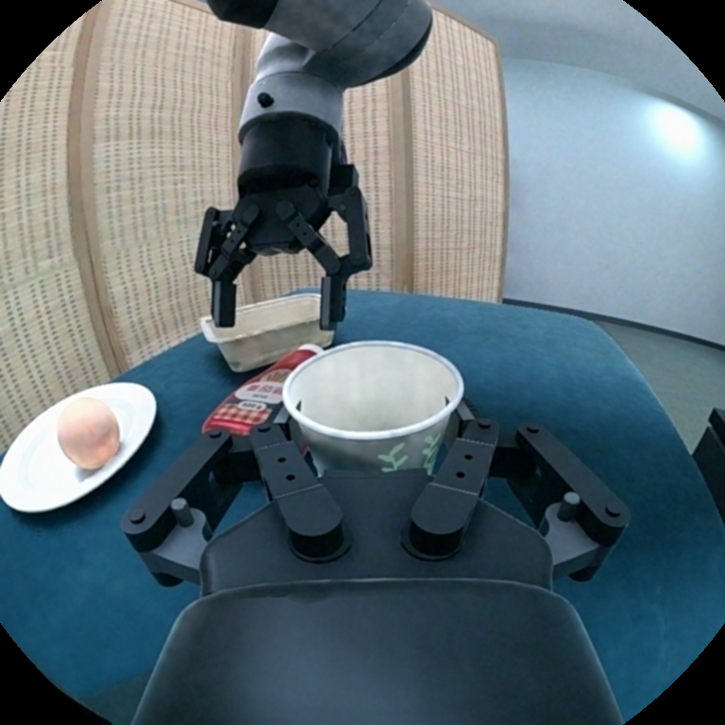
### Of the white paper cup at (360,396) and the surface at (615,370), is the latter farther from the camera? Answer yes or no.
Yes.

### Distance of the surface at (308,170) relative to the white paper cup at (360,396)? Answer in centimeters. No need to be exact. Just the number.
16

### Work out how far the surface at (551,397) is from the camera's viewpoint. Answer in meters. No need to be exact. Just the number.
0.28

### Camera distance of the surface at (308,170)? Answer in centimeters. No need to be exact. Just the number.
19

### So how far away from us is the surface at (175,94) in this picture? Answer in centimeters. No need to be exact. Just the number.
47

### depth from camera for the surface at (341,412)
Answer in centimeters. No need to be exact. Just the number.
17

